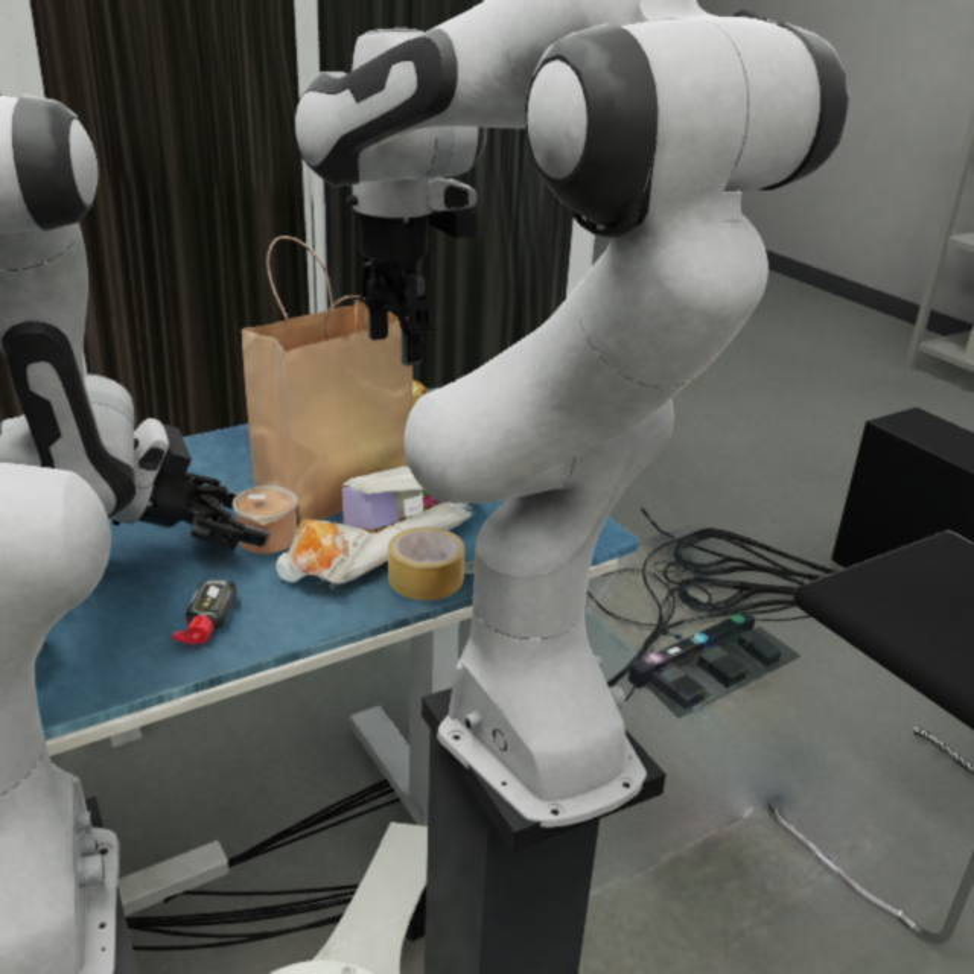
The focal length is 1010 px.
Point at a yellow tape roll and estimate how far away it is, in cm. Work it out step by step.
Pixel: (410, 550)
Opposite edges: (388, 563), (464, 563)
Span in pixels = 464 - 388 = 76 px
True span ≈ 9.5 cm
Depth = focal length × true span / span in pixels = 1010 × 9.5 / 76 = 126.2 cm
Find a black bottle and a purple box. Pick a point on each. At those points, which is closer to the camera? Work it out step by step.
Black bottle: pixel (212, 595), depth ≈ 120.7 cm
Purple box: pixel (353, 506), depth ≈ 134.7 cm
Compare the depths: 120.7 < 134.7
Answer: black bottle
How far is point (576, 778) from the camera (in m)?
0.941
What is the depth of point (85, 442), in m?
1.035
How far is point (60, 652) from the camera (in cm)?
114.6
